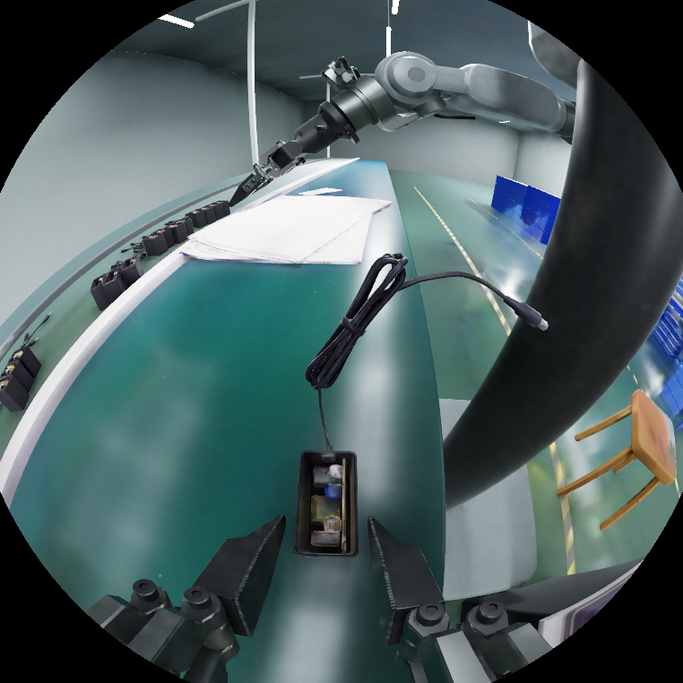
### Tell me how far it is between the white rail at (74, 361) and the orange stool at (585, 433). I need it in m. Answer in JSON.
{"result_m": 1.551}

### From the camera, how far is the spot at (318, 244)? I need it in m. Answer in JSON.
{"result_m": 0.368}

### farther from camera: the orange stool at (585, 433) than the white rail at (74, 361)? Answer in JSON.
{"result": true}

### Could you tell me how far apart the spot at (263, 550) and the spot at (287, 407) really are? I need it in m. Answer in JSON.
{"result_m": 0.116}

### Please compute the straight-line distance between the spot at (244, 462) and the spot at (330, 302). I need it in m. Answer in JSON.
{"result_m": 0.179}

